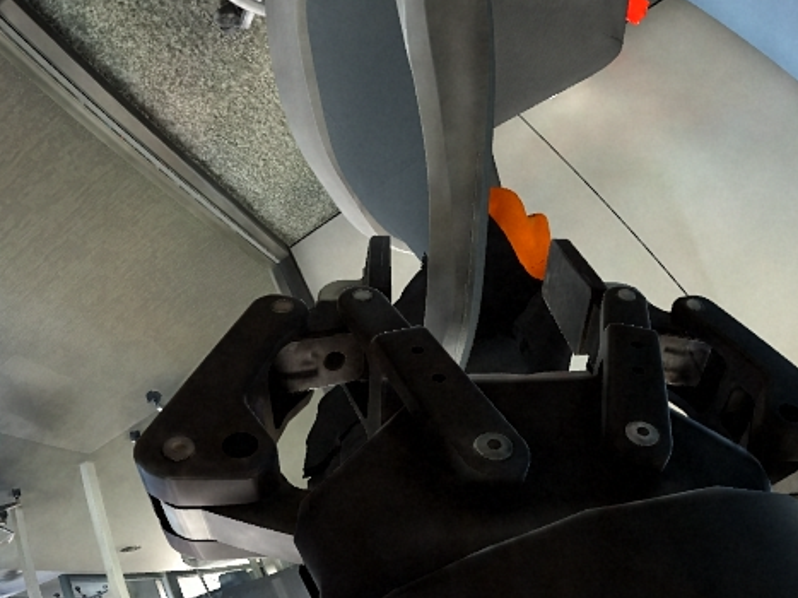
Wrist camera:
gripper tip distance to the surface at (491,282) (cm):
13
